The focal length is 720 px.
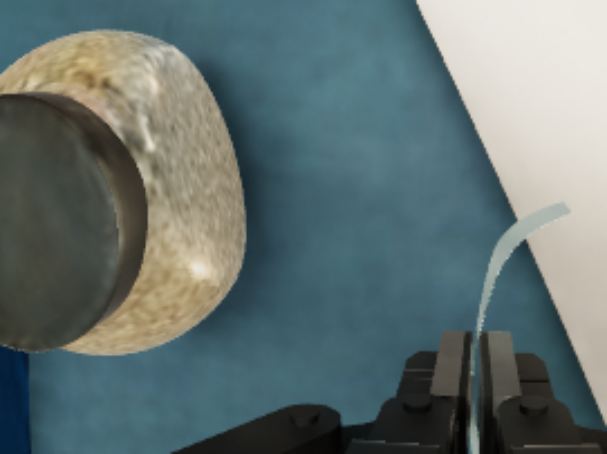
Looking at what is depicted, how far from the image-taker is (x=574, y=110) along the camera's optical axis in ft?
0.692

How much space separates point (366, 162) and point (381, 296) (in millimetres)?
48

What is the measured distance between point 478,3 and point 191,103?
9.3 cm

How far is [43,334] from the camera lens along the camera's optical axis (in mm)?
174

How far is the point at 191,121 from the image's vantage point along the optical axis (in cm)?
20.9

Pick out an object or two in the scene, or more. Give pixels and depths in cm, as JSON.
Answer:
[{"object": "curved strip", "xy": [507, 244], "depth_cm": 14.2}, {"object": "clear jar", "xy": [184, 220], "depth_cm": 19.0}]

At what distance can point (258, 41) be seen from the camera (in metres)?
0.242

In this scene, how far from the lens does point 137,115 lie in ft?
0.591

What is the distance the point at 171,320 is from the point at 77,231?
0.045 metres

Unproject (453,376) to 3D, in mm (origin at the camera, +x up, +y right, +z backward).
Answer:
(-28, 27, -128)

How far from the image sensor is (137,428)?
28.6 centimetres

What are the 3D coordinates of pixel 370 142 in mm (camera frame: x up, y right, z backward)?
(29, 22, -240)

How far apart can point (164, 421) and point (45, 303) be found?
0.126 metres

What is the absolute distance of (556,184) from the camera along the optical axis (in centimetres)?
21.8

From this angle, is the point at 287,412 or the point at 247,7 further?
the point at 247,7

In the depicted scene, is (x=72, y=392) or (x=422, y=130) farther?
(x=72, y=392)

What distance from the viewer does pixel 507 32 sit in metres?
0.212
